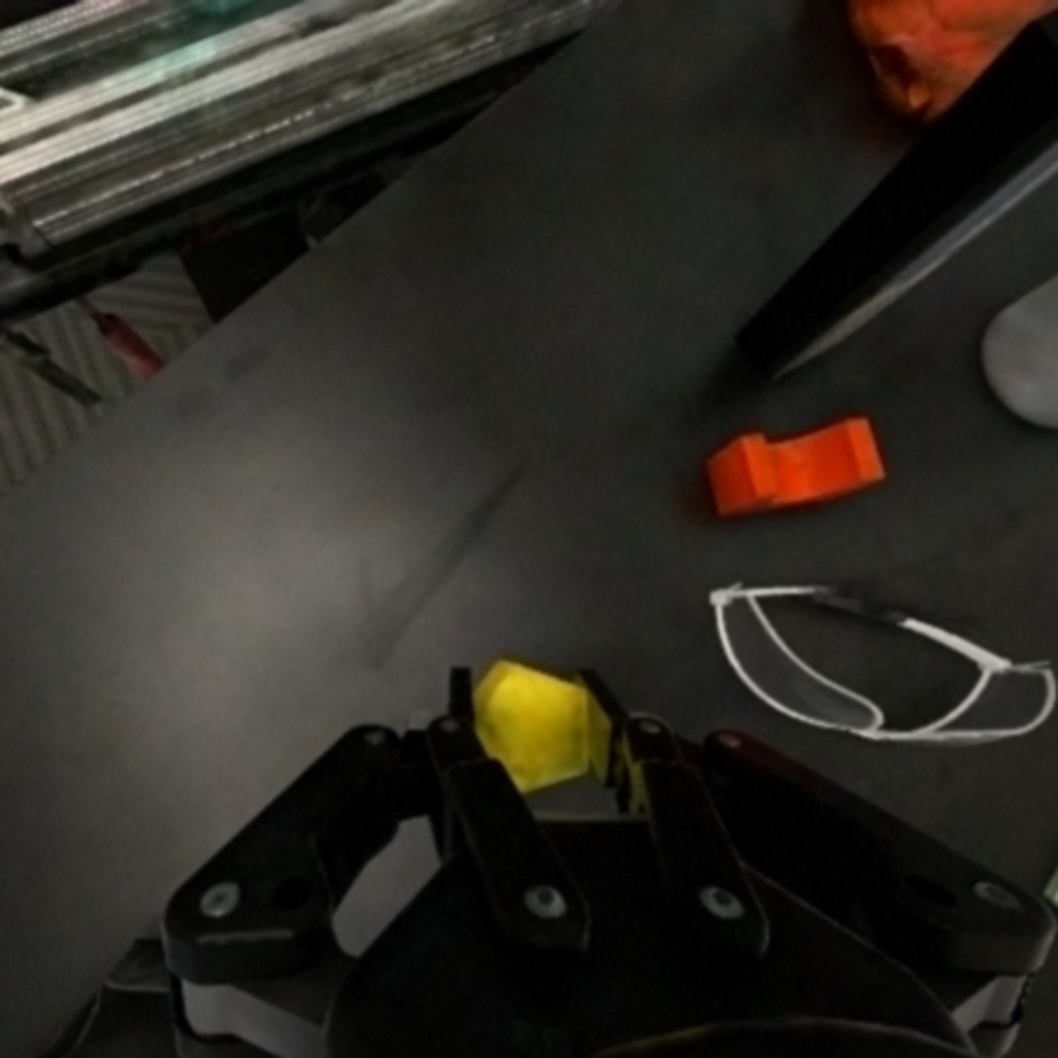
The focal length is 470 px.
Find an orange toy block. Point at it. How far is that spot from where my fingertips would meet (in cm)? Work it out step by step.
Where the fingertips would meet: at (521, 696), depth ≈ 16.9 cm
Orange toy block: at (733, 477), depth ≈ 21.9 cm
Forward = object depth − fingertip depth = 21.9 − 16.9 = 5.0 cm
Right of the fingertips ≈ 10.5 cm
Down from the fingertips ≈ -8.8 cm
Total distance = √(forward² + right² + down²) = √(5.0² + 10.5² + (-8.8)²) = 14.6 cm
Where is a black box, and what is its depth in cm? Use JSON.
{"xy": [918, 207], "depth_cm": 16.2}
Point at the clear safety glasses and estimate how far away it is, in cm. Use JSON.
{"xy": [1013, 708], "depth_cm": 20.8}
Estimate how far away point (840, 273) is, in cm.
19.1
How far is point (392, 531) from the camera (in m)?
0.224
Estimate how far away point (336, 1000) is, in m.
0.061
